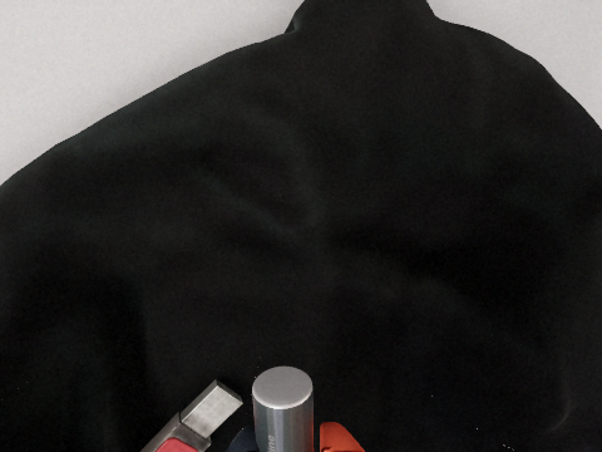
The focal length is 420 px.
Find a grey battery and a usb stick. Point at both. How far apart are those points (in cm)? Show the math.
Grey battery: at (272, 418), depth ~ 9.1 cm
Usb stick: at (212, 404), depth ~ 14.0 cm
Gap across the image ~ 2.9 cm
Depth gap = 14.0 - 9.1 = 4.9 cm
Distance = sqrt(gap across the image**2 + depth gap**2) = sqrt(2.9**2 + 4.9**2) = 5.7 cm
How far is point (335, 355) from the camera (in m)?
0.159
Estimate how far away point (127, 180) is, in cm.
8.2
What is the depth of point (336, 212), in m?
0.124
